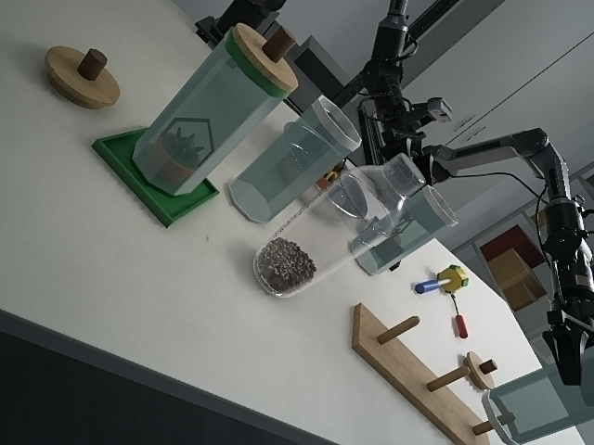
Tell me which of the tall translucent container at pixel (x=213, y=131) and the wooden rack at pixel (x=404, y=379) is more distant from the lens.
wooden rack
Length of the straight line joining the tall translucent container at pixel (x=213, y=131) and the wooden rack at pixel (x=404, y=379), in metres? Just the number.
0.441
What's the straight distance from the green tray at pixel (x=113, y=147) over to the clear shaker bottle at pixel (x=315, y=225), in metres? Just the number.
0.236
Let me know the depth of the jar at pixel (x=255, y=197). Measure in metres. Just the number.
0.567
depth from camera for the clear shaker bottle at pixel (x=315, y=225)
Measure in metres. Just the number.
0.464
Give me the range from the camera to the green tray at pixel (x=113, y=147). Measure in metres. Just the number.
0.461
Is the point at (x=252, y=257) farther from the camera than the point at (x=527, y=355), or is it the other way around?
point at (x=527, y=355)
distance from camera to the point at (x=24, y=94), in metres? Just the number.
0.420
